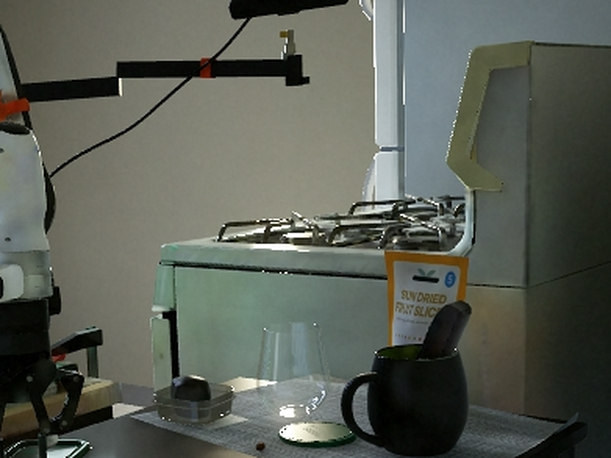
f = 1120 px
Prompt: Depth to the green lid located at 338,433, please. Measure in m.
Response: around 1.26 m

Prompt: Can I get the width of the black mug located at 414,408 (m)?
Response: around 0.13 m

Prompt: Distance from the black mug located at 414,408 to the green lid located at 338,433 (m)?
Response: around 0.13 m

